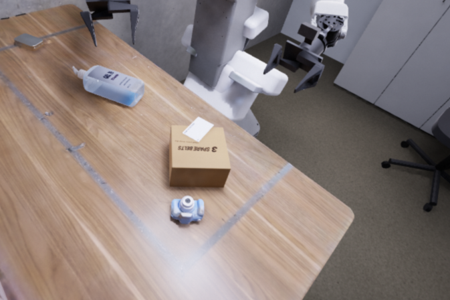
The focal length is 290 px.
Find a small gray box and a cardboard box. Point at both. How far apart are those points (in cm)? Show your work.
Small gray box: pixel (28, 44), depth ≈ 108.9 cm
Cardboard box: pixel (188, 163), depth ≈ 72.6 cm
Gap in the image plane ≈ 73.9 cm
Depth gap = 108.9 − 72.6 = 36.3 cm
Total distance = √(gap in the image plane² + depth gap²) = √(73.9² + 36.3²) = 82.3 cm
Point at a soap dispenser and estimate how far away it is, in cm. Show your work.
Location: (121, 89)
Edge pixels: (84, 74), (143, 96)
Apparent size = √((143 − 84)² + (96 − 74)²) = 63 px
Physical size ≈ 19.9 cm
Distance from the camera = focal length × physical size / apparent size = 290 × 19.9 / 63 = 91.6 cm
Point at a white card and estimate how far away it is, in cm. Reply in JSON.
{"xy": [194, 130], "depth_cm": 80.6}
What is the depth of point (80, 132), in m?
0.860
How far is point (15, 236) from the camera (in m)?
0.635
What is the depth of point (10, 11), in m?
1.249
